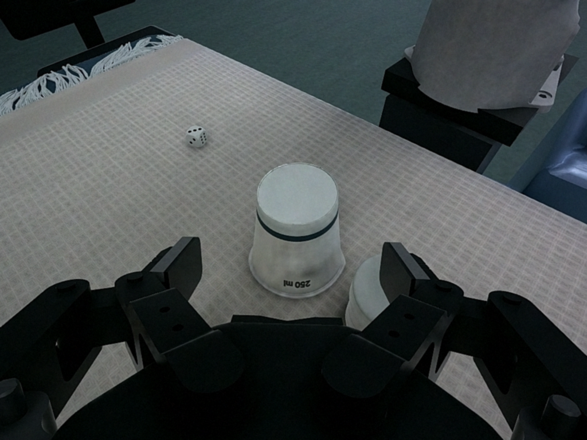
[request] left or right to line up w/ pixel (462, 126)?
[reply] From what I can see, right.
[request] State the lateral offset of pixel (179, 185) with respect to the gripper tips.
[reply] Best guess: 11.5 centimetres to the left.
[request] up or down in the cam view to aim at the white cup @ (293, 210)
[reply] Up from the camera's view.
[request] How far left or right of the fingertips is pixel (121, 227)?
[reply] About 15.4 centimetres to the left, I think.
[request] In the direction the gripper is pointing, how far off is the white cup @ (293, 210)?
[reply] 3.7 centimetres or so.
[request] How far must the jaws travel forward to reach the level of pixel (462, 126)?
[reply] 24.8 centimetres or so.
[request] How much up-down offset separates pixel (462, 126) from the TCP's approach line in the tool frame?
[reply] A correction of 5.1 centimetres up.
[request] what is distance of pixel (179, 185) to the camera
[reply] Maybe 31.0 centimetres.
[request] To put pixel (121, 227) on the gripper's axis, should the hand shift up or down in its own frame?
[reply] Move the gripper down.
